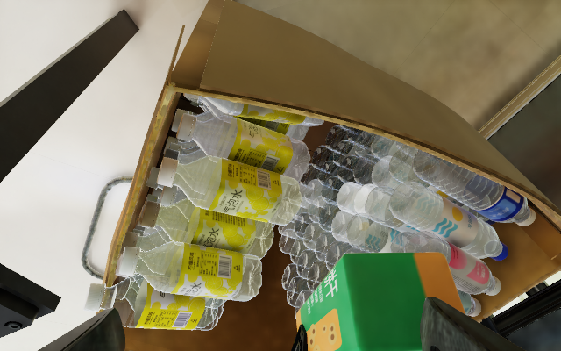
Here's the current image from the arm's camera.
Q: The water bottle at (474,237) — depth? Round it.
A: About 49 cm from the camera.
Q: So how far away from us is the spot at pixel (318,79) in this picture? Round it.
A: Estimated at 34 cm.
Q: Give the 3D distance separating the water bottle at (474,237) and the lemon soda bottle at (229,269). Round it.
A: My estimate is 37 cm.
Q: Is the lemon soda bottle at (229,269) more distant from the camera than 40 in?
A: no
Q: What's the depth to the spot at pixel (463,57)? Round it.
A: Roughly 74 cm from the viewpoint.
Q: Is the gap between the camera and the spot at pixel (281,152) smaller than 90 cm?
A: yes
